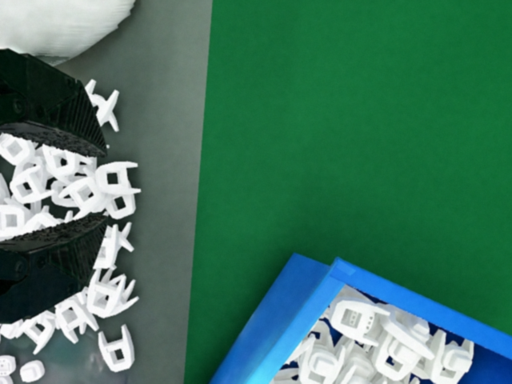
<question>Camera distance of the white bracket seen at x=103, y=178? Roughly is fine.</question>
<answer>About 22 centimeters.</answer>
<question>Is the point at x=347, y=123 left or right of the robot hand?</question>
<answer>Right.</answer>
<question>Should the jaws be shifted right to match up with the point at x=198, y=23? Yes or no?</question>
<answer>Yes.</answer>
